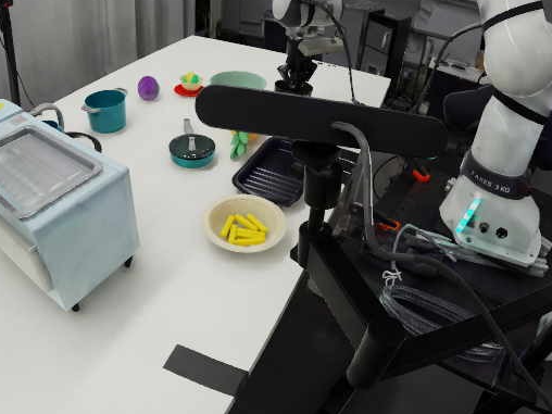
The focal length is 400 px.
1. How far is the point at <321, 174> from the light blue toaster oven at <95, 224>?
approximately 40.4 cm
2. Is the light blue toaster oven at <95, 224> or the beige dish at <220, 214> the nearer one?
the light blue toaster oven
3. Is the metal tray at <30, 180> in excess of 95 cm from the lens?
no
